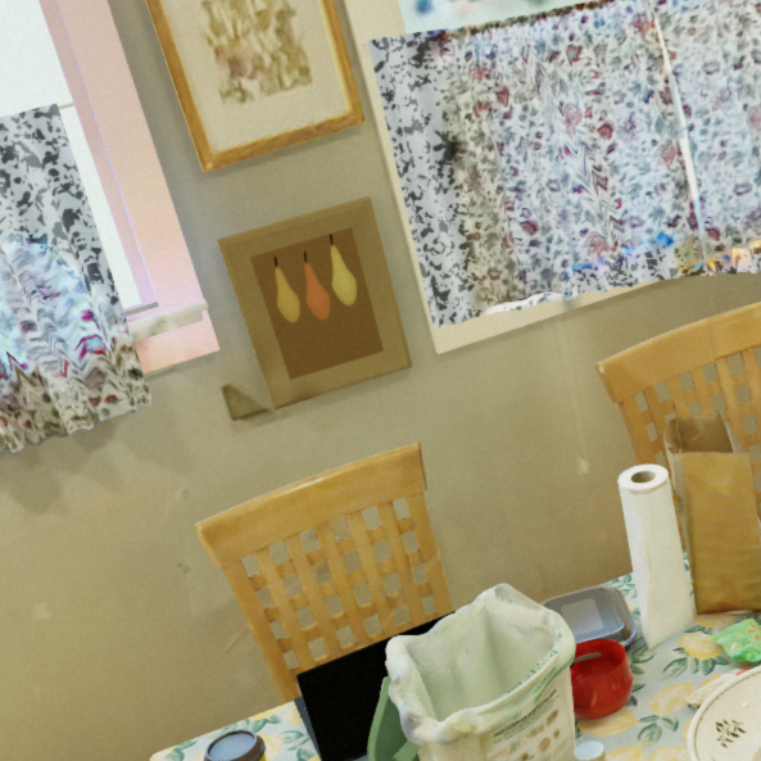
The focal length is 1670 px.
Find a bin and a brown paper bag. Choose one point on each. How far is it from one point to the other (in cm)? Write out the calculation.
Bin: pixel (499, 648), depth ≈ 248.2 cm
Brown paper bag: pixel (711, 543), depth ≈ 269.4 cm
Offset across the image ≈ 35.5 cm
Depth offset = 269.4 - 248.2 = 21.2 cm
Straight-line distance = sqrt(offset across the image^2 + depth offset^2) = sqrt(35.5^2 + 21.2^2) = 41.3 cm
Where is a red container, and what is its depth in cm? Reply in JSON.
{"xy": [596, 684], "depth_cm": 252.4}
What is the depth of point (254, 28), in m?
3.31
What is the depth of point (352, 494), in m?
3.09
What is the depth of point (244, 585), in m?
3.01
